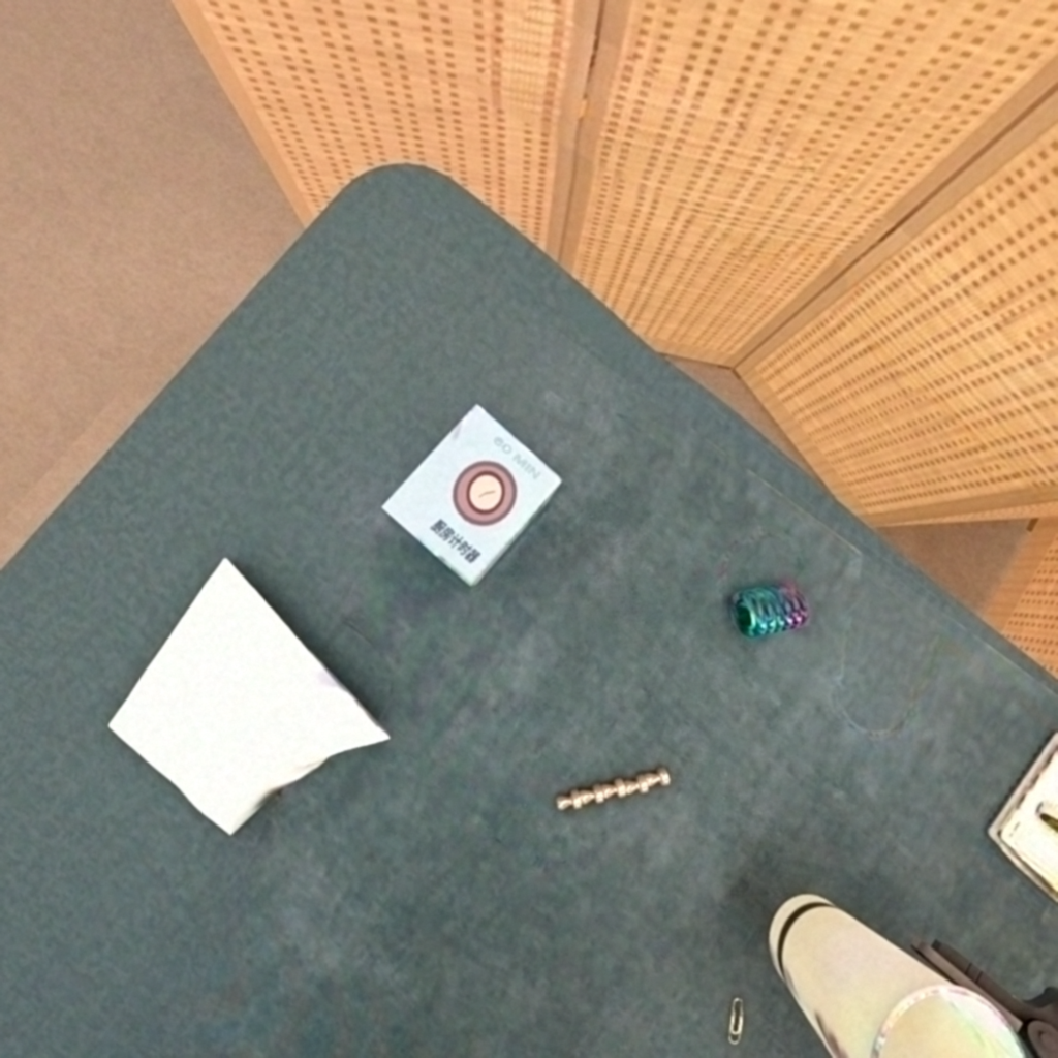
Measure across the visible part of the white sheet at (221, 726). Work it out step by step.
True size ≈ 12.4 cm
Endpoints: (167, 777), (306, 648)
Size in pixels = sqrt((306 - 167)^2 + (777 - 648)^2) = 190 px
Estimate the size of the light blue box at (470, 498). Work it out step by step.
True size ≈ 8.6 cm
Endpoints: (427, 547), (520, 442)
Size in pixels = sqrt((520 - 427)^2 + (547 - 442)^2) = 140 px
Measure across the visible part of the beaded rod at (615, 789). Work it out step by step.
True size ≈ 8.2 cm
Endpoints: (557, 804), (668, 776)
Size in pixels = sqrt((668 - 557)^2 + (804 - 776)^2) = 114 px
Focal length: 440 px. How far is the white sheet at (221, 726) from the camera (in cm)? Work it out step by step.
Depth = focal length * true size / size in pixels = 440 * 12.4 / 190 = 28.7 cm
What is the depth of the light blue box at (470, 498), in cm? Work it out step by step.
Depth = focal length * true size / size in pixels = 440 * 8.6 / 140 = 27.0 cm
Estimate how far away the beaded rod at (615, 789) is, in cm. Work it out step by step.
Depth = focal length * true size / size in pixels = 440 * 8.2 / 114 = 31.6 cm
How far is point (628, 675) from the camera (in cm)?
33.8
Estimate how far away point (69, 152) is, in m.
1.11
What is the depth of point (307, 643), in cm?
32.5
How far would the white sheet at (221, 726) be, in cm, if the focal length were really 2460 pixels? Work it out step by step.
Depth = focal length * true size / size in pixels = 2460 * 12.4 / 190 = 160.5 cm
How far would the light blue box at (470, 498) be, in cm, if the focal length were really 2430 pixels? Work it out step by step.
Depth = focal length * true size / size in pixels = 2430 * 8.6 / 140 = 149.3 cm
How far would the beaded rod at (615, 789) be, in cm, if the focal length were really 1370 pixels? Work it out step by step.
Depth = focal length * true size / size in pixels = 1370 * 8.2 / 114 = 98.5 cm
